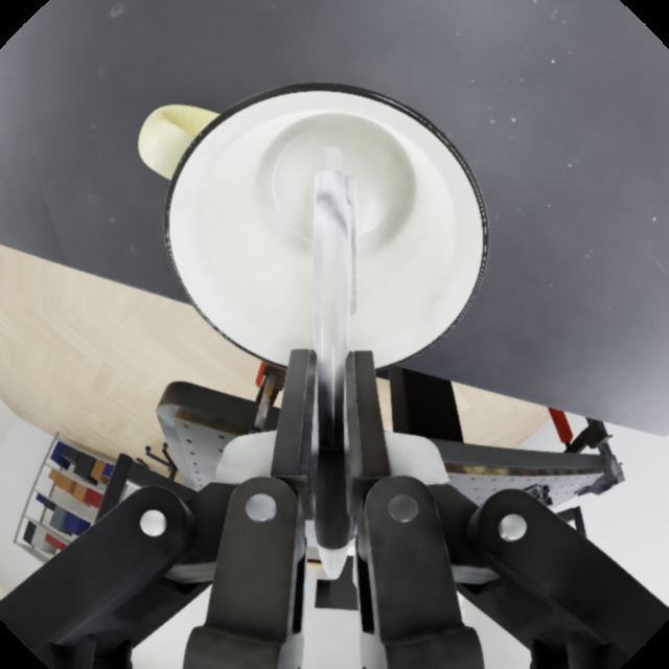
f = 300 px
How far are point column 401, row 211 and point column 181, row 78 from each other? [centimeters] 13.9
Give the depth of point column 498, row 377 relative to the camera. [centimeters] 24.0
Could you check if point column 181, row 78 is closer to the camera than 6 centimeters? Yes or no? no
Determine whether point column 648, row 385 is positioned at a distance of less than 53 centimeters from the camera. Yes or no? yes
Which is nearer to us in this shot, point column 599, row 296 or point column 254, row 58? point column 254, row 58
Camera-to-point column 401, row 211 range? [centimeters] 14.4
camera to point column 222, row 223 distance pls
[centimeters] 10.4
